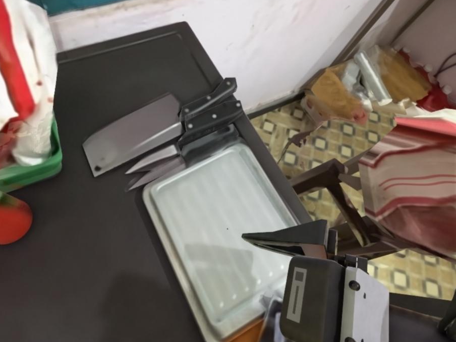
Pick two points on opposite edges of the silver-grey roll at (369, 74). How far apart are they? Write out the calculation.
True size ≈ 24.9 cm
Edge pixels: (357, 52), (386, 104)
Apparent size = √((386 − 357)² + (104 − 52)²) = 60 px
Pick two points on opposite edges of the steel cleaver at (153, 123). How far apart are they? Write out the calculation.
True size ≈ 25.4 cm
Edge pixels: (87, 157), (236, 83)
Apparent size = √((236 − 87)² + (157 − 83)²) = 166 px
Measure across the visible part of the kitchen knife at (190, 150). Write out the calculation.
True size ≈ 15.3 cm
Edge pixels: (142, 176), (235, 128)
Apparent size = √((235 − 142)² + (176 − 128)²) = 105 px
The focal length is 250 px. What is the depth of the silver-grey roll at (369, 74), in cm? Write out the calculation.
Depth = focal length × true size / apparent size = 250 × 24.9 / 60 = 103.8 cm
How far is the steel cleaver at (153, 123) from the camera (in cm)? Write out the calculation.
Depth = focal length × true size / apparent size = 250 × 25.4 / 166 = 38.3 cm
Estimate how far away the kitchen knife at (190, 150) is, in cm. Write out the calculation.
Depth = focal length × true size / apparent size = 250 × 15.3 / 105 = 36.4 cm
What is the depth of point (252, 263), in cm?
31.1
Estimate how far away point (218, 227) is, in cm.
32.4
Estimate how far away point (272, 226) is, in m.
0.33
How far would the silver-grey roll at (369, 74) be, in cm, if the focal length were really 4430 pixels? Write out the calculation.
Depth = focal length × true size / apparent size = 4430 × 24.9 / 60 = 1838.5 cm
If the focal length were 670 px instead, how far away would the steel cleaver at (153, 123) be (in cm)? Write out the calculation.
Depth = focal length × true size / apparent size = 670 × 25.4 / 166 = 102.5 cm
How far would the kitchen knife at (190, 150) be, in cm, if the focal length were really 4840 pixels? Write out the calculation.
Depth = focal length × true size / apparent size = 4840 × 15.3 / 105 = 705.3 cm
